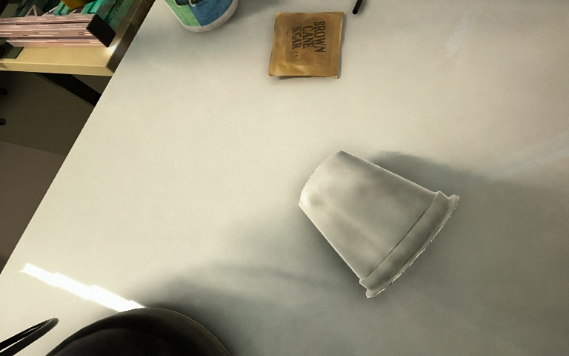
deeper of the tipped pod near <388, 215> and the brown sugar packet near <300, 37>:
The brown sugar packet.
true distance the tipped pod near <388, 215> to the brown sugar packet near <300, 37>:
14.4 cm.
farther from viewpoint the surface at <130, 327> vs the surface at <112, 32>:
The surface at <112, 32>.
camera-to-surface at <305, 37> distance:
14.3 cm.
